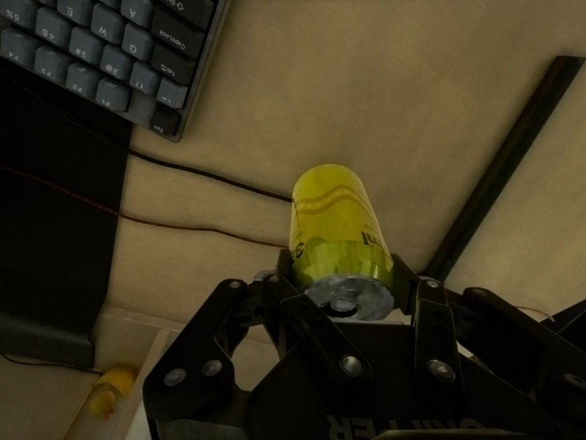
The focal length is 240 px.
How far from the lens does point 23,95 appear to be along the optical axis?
210mm

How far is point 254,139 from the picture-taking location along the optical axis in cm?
23.7

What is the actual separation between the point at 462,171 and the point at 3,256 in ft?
1.95

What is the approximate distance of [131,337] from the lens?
0.43 m

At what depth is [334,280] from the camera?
124mm

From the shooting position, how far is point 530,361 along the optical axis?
0.09 metres

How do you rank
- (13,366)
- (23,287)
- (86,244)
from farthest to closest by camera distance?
1. (13,366)
2. (23,287)
3. (86,244)

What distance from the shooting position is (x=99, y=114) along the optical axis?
22.0cm

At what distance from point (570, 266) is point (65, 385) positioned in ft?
2.96

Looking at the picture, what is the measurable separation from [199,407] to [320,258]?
79mm

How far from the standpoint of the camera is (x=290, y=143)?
0.24 meters

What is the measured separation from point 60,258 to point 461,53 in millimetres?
516

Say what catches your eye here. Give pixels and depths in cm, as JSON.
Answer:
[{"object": "keyboard cable", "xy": [73, 120], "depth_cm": 21.6}, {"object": "yellow rubber duck", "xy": [123, 377], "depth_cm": 48.7}, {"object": "red mouse cable", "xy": [73, 194], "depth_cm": 26.4}, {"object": "black monitor stand", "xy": [554, 90], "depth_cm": 19.9}]

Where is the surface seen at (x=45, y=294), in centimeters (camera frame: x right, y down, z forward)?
(-37.5, 11.2, 36.1)

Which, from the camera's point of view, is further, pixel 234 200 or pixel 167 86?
pixel 234 200

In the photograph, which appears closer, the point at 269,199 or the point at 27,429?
the point at 269,199

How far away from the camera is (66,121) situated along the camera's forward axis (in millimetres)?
223

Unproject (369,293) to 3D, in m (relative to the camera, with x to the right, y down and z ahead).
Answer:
(0.042, 0.040, 0.129)
